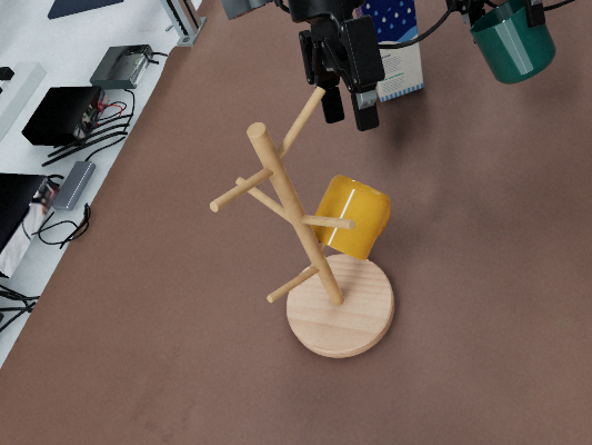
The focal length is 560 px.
range delta the grey hub located at (73, 187) minus the green mug located at (533, 51) ... 35.2cm
range delta the spot at pixel (439, 177) minus the spot at pixel (485, 377) ... 16.3cm
range delta the wooden mug stand located at (352, 289) minus the spot at pixel (590, 414) ... 12.5cm
range delta the spot at pixel (561, 254) minus the spot at pixel (365, 40) ... 17.2cm
